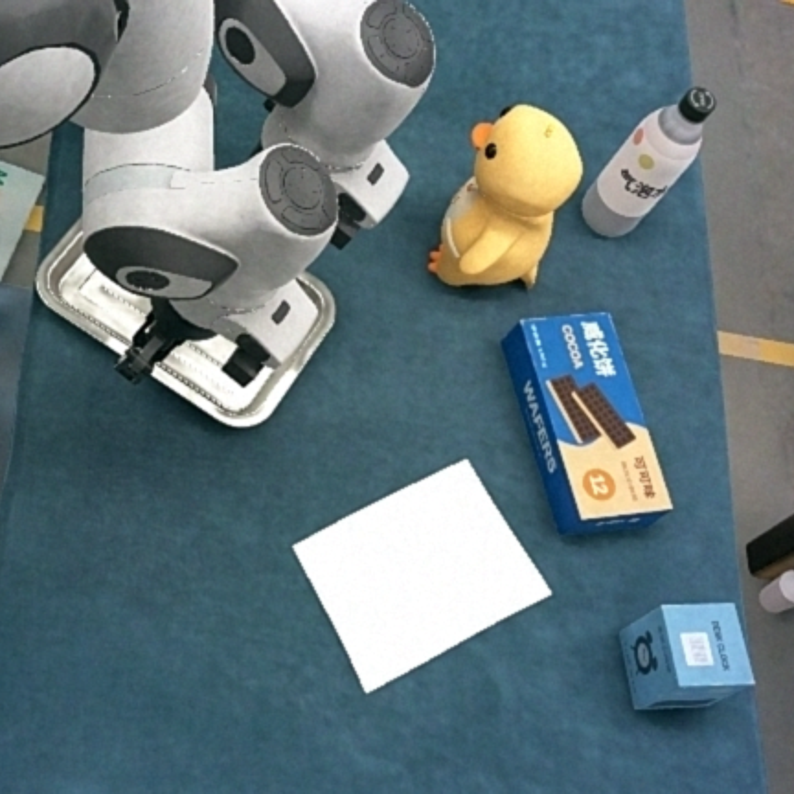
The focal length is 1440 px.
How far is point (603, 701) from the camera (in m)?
1.302
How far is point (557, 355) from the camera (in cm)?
139.2
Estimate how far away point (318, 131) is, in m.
1.161
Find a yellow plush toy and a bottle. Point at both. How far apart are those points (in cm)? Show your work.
Yellow plush toy: pixel (511, 210), depth ≈ 135.2 cm
Bottle: pixel (627, 199), depth ≈ 146.0 cm
Offset in the image plane ≈ 14.2 cm
Depth offset = 146.0 - 135.2 = 10.8 cm
Total distance = √(offset in the image plane² + depth offset²) = √(14.2² + 10.8²) = 17.8 cm
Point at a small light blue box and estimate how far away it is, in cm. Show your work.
Pixel: (691, 653)
Edge pixels: (626, 667), (744, 643)
Span in pixels = √((744 - 626)² + (667 - 643)²) = 120 px
Physical span ≈ 10.7 cm
Distance = focal length · physical span / span in pixels = 1440 · 10.7 / 120 = 128.4 cm
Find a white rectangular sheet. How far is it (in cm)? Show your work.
Pixel: (388, 592)
Edge pixels: (382, 500), (458, 643)
Span in pixels = √((458 - 382)² + (643 - 500)²) = 162 px
Physical span ≈ 14.7 cm
Distance = focal length · physical span / span in pixels = 1440 · 14.7 / 162 = 130.7 cm
